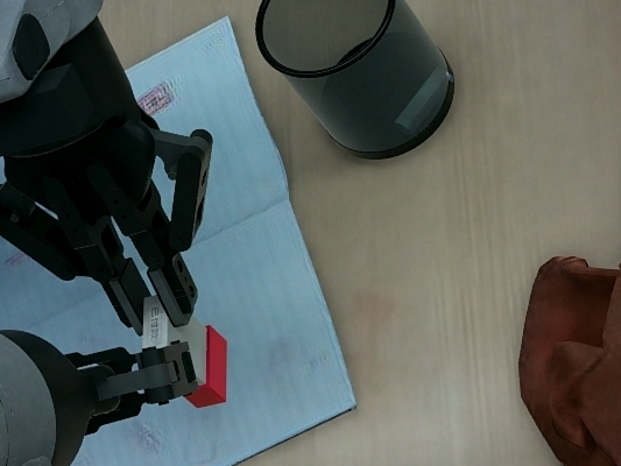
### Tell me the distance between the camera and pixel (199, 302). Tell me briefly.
From the lens, pixel (199, 302) is about 1221 millimeters away.

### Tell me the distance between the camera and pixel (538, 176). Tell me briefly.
From the lens, pixel (538, 176) is about 1168 millimeters away.

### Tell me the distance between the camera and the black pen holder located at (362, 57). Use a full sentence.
From the lens, the black pen holder located at (362, 57) is about 1133 millimeters away.

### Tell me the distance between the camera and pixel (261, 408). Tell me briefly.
From the lens, pixel (261, 408) is about 1170 millimeters away.

